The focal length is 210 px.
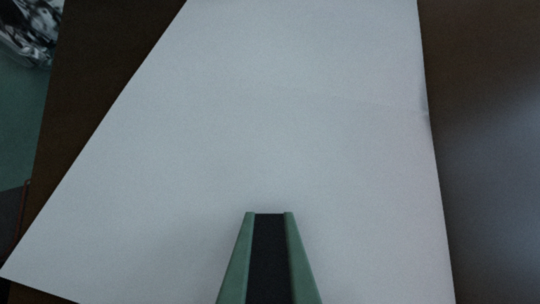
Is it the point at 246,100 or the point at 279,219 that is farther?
the point at 246,100

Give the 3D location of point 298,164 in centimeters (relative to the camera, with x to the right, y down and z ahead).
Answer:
(1.7, 0.7, 12.9)

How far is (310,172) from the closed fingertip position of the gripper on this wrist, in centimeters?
4.3

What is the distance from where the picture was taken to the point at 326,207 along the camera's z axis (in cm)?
11.7

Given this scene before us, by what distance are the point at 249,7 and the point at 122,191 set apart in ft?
0.618

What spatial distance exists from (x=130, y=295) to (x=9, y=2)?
66.70 inches

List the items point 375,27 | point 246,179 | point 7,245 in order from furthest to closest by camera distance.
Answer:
point 7,245 → point 375,27 → point 246,179

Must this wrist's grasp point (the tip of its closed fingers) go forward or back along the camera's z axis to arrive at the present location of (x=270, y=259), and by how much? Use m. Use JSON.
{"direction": "back", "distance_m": 0.028}

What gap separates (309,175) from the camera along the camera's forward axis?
125 millimetres

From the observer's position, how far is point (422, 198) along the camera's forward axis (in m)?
0.119

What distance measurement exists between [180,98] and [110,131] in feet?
0.161

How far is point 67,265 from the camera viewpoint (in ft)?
0.350

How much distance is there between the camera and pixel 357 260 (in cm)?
10.5

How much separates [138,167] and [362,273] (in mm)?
135

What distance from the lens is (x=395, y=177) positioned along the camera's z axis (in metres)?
0.125

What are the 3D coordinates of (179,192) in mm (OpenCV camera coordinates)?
(-51, 23, 122)

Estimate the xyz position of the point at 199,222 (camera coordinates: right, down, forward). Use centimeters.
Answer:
(-3.8, 3.8, 11.4)

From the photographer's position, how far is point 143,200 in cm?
12.0

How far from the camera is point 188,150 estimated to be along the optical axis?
0.438 ft

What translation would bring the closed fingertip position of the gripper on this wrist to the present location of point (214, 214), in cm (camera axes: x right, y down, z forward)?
(-3.0, -0.6, 1.2)

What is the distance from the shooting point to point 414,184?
0.123 meters

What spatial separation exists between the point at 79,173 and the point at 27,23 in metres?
1.606

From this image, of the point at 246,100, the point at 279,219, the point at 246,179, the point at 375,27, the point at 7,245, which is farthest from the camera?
the point at 7,245

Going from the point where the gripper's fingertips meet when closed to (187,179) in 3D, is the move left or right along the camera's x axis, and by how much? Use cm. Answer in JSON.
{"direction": "left", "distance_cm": 4.8}

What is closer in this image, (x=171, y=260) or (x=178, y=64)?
(x=171, y=260)

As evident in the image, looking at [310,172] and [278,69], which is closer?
[310,172]
